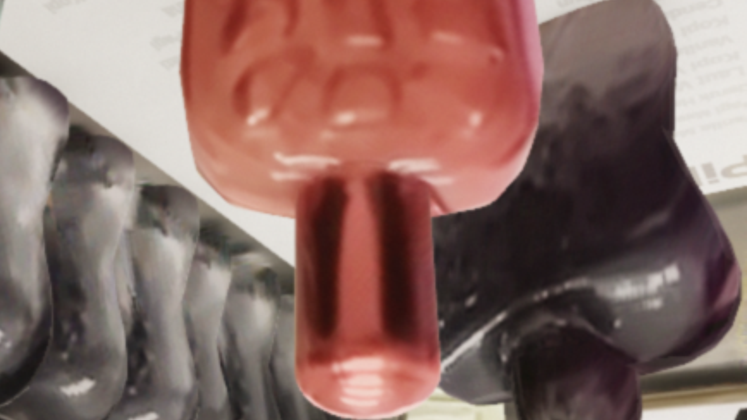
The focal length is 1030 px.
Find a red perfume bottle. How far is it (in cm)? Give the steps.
Pixel: (362, 121)
Endpoints: (186, 113), (538, 109)
Size in the image = √((538 − 186)² + (113 − 109)²) = 352 px
True size ≈ 5.5 cm
Distance from the camera = focal length × true size ÷ size in the image = 1030 × 5.5 ÷ 352 = 16.1 cm
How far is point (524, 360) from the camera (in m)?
0.22
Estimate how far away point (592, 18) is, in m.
0.24
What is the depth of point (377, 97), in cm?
16.0
